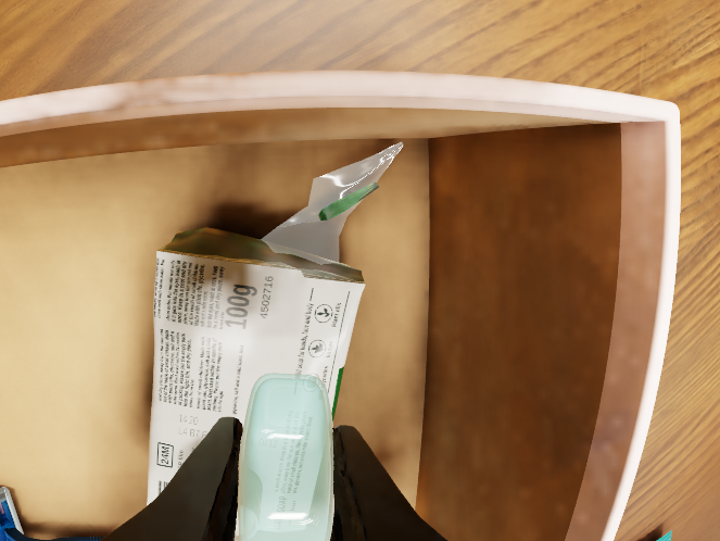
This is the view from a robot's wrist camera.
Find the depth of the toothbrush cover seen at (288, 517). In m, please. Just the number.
0.071

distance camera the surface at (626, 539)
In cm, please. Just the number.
22.2

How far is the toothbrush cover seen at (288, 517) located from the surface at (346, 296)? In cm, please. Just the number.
6.8

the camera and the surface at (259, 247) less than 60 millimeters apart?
No

